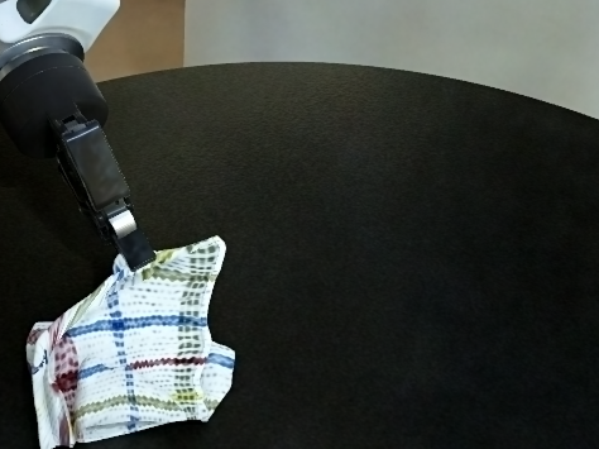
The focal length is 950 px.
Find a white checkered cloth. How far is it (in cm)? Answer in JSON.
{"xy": [121, 348], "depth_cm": 66.3}
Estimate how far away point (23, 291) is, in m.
0.73
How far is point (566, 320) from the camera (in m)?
0.78
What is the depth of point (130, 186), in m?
0.84
